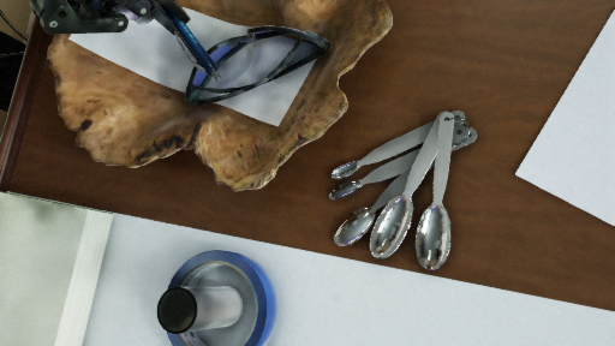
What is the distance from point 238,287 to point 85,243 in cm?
14.6

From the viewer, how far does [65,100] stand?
1.587 feet

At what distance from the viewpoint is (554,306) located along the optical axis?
0.379m

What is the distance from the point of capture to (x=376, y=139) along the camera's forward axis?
44.3 centimetres

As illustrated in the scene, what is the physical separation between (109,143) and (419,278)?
0.287 metres

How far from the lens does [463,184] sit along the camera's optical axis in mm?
415

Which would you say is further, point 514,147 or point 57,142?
point 57,142

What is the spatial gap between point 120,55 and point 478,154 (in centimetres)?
34.2

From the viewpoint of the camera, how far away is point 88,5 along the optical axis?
15.15 inches

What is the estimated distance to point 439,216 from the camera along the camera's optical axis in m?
0.411

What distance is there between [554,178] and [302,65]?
0.214m

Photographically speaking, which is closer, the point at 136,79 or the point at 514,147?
the point at 514,147

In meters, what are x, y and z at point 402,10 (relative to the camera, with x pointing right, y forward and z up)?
(0.082, 0.459, 0.140)

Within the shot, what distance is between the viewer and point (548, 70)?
412mm

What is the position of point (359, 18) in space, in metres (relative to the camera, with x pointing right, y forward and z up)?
(0.041, 0.423, 0.122)

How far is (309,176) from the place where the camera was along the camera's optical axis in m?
0.455

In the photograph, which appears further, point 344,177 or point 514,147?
point 344,177
